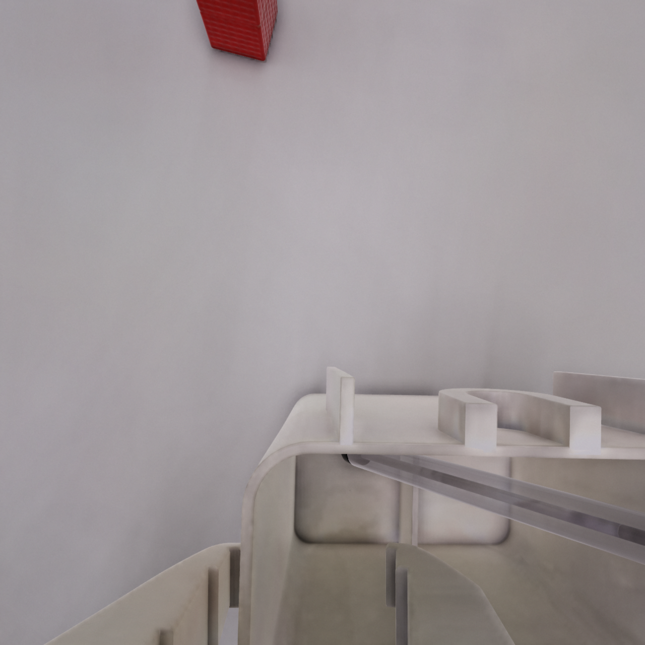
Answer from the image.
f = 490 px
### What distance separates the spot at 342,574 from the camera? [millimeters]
Roughly 150 mm

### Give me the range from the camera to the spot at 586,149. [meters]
Roughly 0.181 m

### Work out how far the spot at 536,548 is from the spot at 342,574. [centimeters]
Roughly 6.2 cm

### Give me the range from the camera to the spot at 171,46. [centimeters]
Roughly 17.6 cm

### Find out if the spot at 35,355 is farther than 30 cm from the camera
Nope

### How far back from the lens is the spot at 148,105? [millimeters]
Roughly 175 mm

